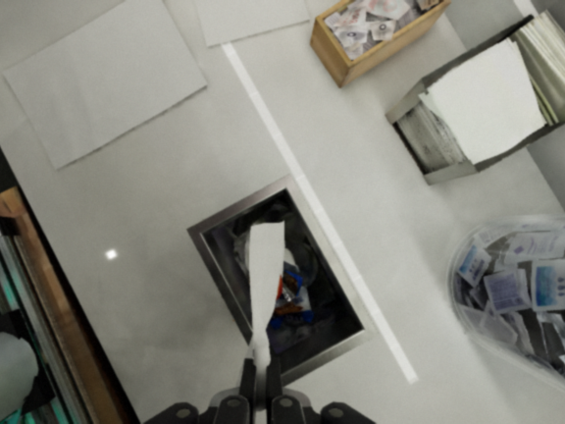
depth to the spot at pixel [75, 137] (inches):
17.6
the white tissue at [274, 248] distance to camera (inches):
10.3
the napkin at [467, 103] camera distance (inches):
14.7
depth at the wooden box at [360, 55] (inches):
16.7
distance between the spot at pixel [75, 137] and the white tissue at [274, 248] (inches):
16.1
range to the spot at pixel [235, 267] (inches):
29.1
